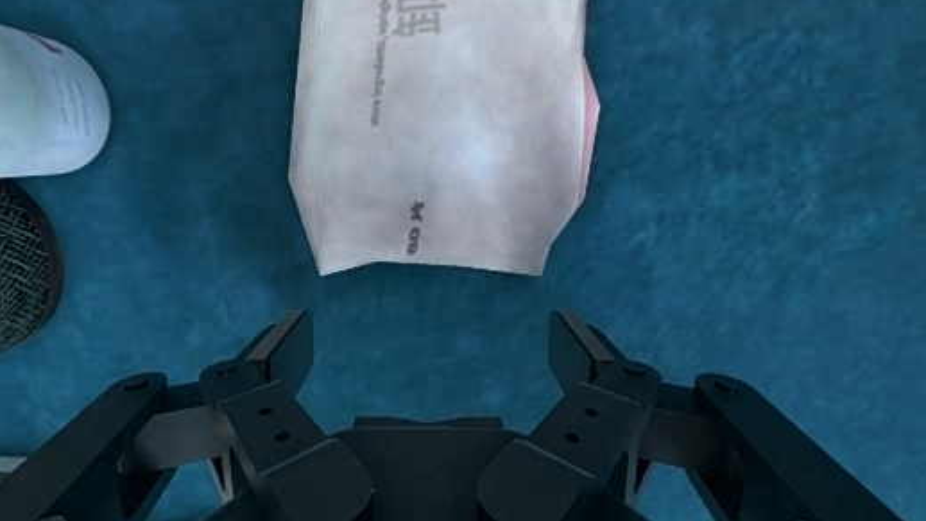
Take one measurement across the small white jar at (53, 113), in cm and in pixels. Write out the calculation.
Actual span: about 4.7 cm
Edges: (46, 37), (59, 173)
Span in the image = sqrt((59 - 46)^2 + (173 - 37)^2) = 137 px
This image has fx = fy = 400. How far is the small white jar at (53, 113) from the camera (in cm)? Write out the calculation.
Distance from the camera = focal length * actual span / span in the image = 400 * 4.7 / 137 = 13.7 cm
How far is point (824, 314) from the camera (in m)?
0.168
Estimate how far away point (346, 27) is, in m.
0.123
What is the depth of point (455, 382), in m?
0.176
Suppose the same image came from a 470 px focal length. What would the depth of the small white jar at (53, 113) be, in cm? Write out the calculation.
Distance from the camera = focal length * actual span / span in the image = 470 * 4.7 / 137 = 16.1 cm
